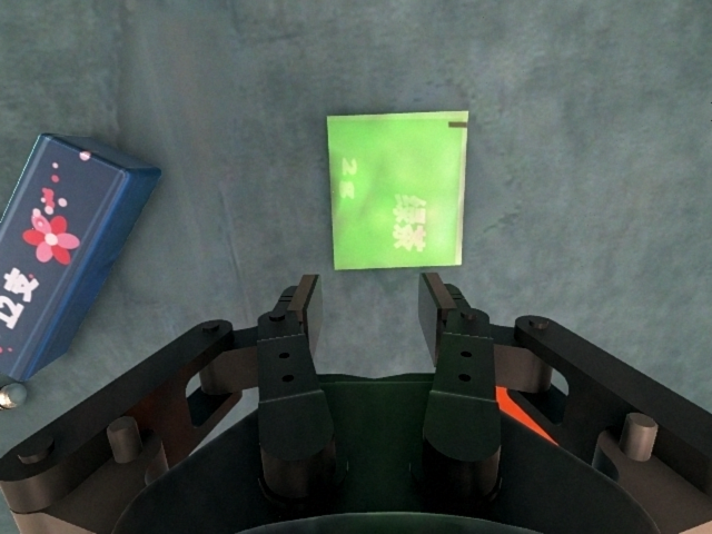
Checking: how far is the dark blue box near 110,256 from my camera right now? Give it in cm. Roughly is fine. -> About 25 cm
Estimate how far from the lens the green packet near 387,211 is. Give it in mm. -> About 246 mm
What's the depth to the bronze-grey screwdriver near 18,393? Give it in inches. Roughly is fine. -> About 11 in
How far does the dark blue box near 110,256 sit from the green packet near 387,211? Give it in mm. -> About 184 mm
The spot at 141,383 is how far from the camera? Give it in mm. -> About 87 mm
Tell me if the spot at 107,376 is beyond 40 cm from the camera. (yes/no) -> No
